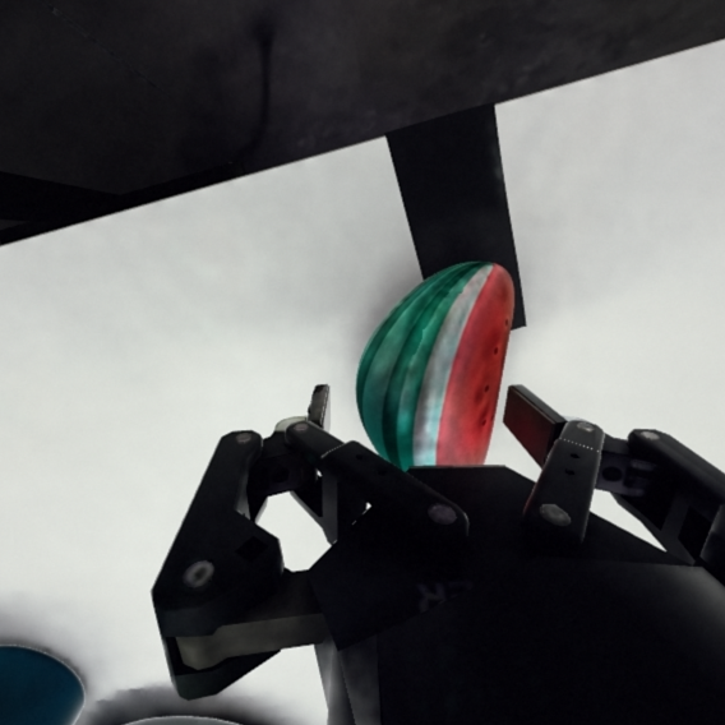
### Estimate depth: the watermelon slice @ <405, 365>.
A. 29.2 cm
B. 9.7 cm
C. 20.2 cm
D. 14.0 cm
D. 14.0 cm

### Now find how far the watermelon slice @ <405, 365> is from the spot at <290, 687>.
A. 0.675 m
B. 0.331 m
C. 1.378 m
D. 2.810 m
B. 0.331 m

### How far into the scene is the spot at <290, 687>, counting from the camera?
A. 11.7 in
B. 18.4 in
A. 11.7 in

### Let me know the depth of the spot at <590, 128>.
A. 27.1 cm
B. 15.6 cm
B. 15.6 cm

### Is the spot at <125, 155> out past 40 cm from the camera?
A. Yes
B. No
A. Yes

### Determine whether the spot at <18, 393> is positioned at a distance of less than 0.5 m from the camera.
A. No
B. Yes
B. Yes

